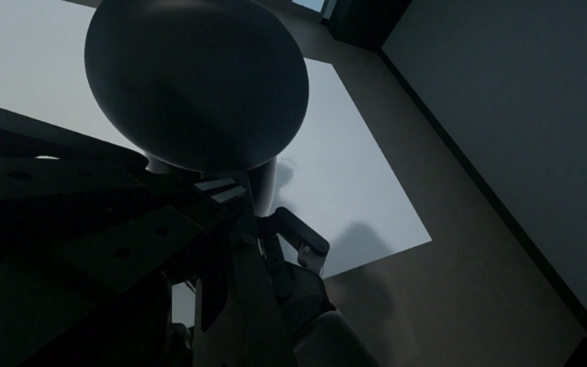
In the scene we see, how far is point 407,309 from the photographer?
116.2 centimetres

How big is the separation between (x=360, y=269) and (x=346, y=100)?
105.3 cm

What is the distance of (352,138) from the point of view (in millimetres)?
580

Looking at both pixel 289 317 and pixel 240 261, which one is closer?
pixel 240 261

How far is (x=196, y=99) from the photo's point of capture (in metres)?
0.087

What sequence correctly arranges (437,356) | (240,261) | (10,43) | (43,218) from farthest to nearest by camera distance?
(437,356) > (10,43) > (240,261) > (43,218)

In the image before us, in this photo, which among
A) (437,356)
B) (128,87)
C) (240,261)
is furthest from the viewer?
(437,356)

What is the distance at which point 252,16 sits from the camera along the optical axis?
0.077 metres

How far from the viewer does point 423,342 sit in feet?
3.589

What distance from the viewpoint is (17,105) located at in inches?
12.06

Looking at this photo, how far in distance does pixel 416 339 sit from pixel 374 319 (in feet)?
0.980

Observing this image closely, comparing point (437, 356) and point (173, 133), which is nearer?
point (173, 133)

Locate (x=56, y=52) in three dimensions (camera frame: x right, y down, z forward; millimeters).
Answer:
(-507, -280, 379)

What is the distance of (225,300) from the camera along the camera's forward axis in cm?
6.3

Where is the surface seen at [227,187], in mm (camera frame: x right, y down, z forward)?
(-37, 2, 99)

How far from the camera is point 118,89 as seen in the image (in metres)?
0.078

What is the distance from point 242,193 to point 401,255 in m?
1.604

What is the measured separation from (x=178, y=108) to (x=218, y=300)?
87 millimetres

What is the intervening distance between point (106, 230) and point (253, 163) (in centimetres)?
10.8

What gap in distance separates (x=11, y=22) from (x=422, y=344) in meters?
2.043

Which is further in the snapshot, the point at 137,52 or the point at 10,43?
the point at 10,43

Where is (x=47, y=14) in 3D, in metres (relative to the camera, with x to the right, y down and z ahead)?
(-0.581, -0.400, 0.420)

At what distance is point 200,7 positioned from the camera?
0.069 m
